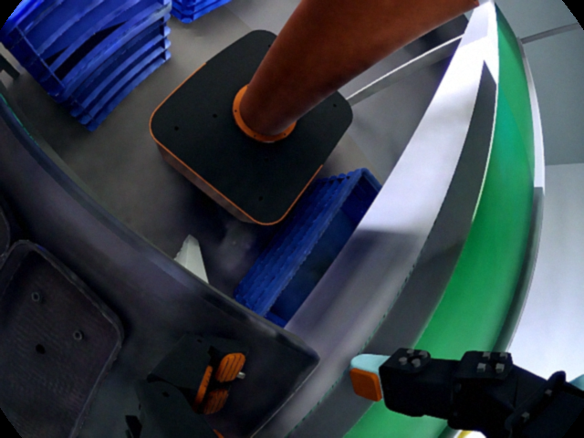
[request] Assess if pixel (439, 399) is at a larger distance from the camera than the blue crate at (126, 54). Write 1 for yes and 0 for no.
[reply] 0
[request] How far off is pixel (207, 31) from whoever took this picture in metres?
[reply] 0.788 meters
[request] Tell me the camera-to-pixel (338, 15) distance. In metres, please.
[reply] 0.207 meters
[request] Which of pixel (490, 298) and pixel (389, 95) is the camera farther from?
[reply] pixel (389, 95)
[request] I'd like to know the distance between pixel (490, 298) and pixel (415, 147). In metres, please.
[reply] 0.296 meters
